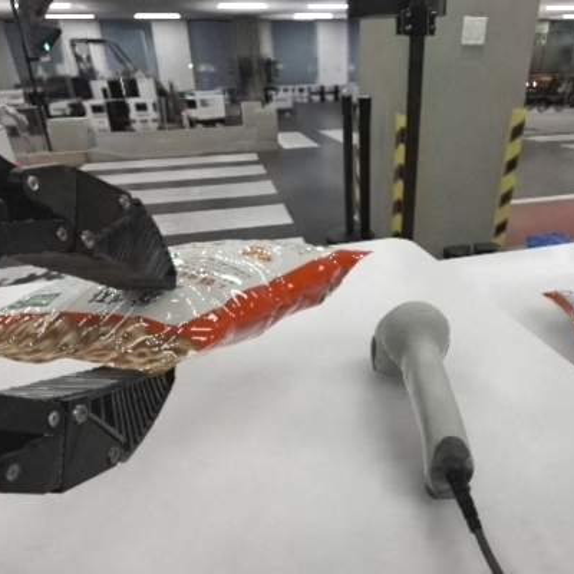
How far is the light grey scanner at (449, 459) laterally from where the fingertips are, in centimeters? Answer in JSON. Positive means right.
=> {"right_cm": 14.8}
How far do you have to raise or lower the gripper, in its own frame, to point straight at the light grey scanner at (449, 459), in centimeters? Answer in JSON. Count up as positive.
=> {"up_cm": -8.2}
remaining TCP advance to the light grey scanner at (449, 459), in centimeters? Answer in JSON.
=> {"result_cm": 9.6}
